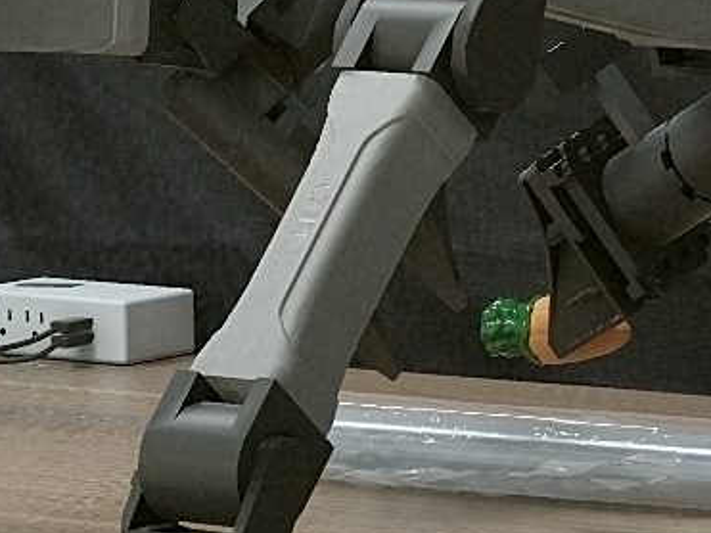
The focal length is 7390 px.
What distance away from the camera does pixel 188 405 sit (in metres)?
3.766

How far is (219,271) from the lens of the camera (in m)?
5.018

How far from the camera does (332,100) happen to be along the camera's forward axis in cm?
384.9

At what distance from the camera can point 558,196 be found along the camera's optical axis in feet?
13.525

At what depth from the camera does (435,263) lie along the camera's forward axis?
4373mm

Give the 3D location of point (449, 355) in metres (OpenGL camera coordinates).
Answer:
(0.062, -0.059, -4.909)

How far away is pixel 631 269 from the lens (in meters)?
4.112

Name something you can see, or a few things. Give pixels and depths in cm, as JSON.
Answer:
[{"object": "white box", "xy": [46, 311], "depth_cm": 501.3}]

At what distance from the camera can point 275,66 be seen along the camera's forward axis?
4348 mm

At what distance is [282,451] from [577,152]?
453 mm

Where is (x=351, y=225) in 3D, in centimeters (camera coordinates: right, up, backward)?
(-0.2, 2.1, -379.3)

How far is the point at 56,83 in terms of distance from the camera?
508.8cm

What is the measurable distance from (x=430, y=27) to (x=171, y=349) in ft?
3.925
